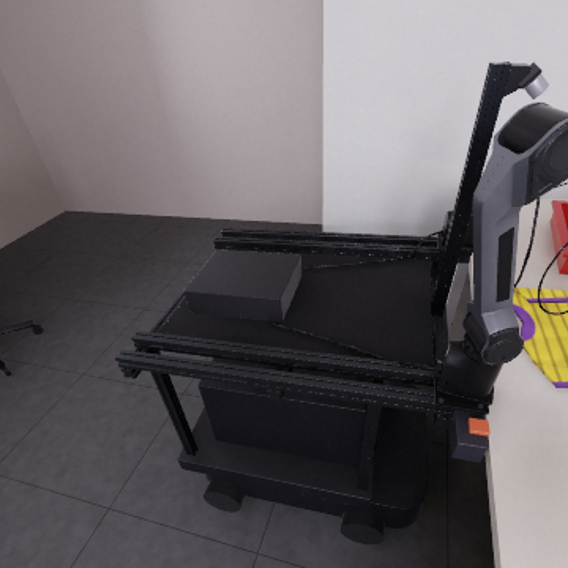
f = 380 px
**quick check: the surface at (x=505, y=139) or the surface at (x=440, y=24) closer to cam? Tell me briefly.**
The surface at (x=505, y=139), by the look of it.

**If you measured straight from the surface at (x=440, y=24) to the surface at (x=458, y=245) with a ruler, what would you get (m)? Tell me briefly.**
Around 0.863 m, point to point.

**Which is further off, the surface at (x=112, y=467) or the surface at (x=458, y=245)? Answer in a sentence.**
The surface at (x=112, y=467) is deeper.

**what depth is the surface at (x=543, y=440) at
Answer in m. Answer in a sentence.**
It's about 0.602 m away.

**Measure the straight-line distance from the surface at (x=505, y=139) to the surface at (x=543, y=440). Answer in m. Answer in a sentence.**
I'd say 0.478 m.

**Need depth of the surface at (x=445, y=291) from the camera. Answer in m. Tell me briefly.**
0.903 m, roughly.

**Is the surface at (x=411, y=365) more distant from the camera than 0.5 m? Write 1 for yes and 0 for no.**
1

